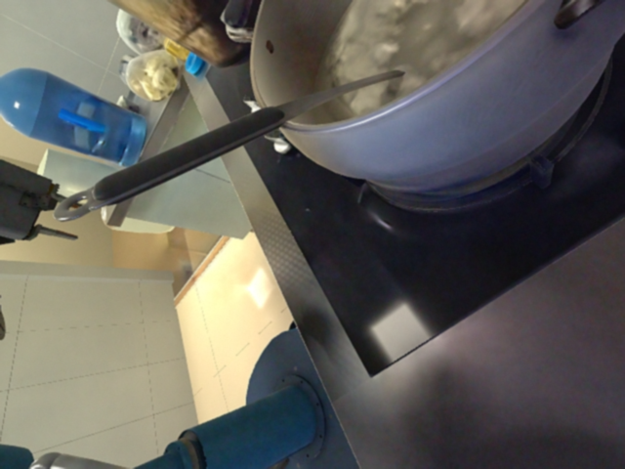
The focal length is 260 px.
The blue water jug seen at (67, 114) and the black pan support seen at (537, 163): which of them is farther from the lens?
Answer: blue water jug
I'd like the distance from the camera to the spot at pixel (434, 142). [metres] Digits only.
Answer: 0.124
Is the distance from the camera to the ladle seen at (173, 160) smaller than the distance from the camera to the spot at pixel (220, 9)? Answer yes or no.
Answer: yes
